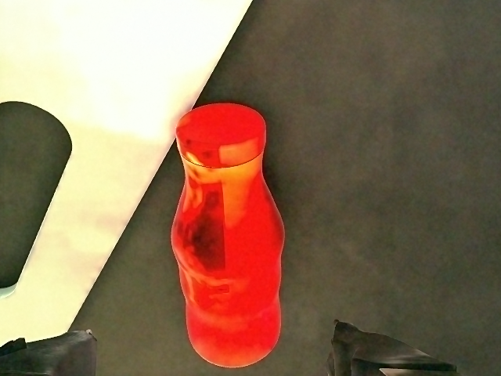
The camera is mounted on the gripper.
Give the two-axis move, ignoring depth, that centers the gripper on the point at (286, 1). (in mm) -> 16 mm to the right and 69 mm up
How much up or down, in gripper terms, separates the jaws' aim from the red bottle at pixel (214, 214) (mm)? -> 21 mm up
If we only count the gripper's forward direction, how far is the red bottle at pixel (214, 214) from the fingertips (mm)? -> 19 mm
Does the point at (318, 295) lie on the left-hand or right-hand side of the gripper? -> right
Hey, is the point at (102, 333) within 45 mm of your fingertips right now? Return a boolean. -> false
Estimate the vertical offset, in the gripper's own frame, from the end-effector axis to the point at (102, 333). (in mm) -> 48 mm down
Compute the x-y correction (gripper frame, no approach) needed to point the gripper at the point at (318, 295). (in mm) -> 32 mm to the right and 28 mm down
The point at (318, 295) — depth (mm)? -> 179 mm
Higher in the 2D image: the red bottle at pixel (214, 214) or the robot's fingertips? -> the red bottle at pixel (214, 214)
